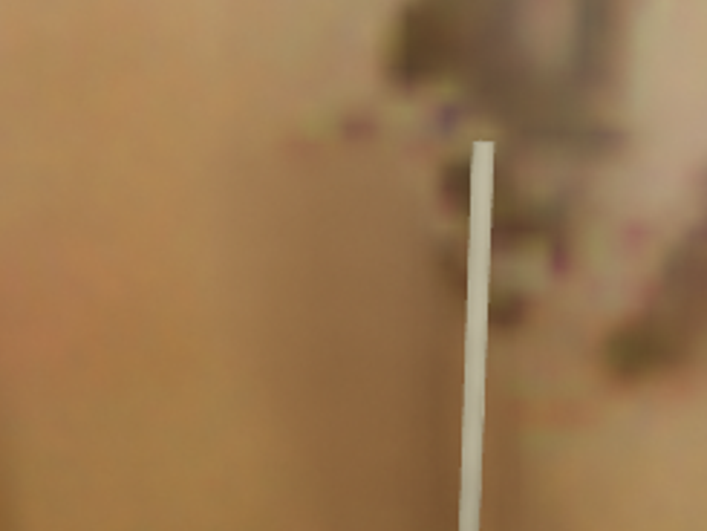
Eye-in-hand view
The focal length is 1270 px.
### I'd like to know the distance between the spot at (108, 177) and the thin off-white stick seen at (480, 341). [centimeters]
About 3.3cm apart.

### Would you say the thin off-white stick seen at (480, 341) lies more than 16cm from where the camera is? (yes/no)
no

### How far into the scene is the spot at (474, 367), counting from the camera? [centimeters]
10.6cm from the camera.

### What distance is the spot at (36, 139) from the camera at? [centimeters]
Looks like 11.1cm.

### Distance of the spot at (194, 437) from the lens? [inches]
The depth is 4.5in.

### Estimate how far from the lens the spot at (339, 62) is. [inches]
I'd estimate 4.2in.

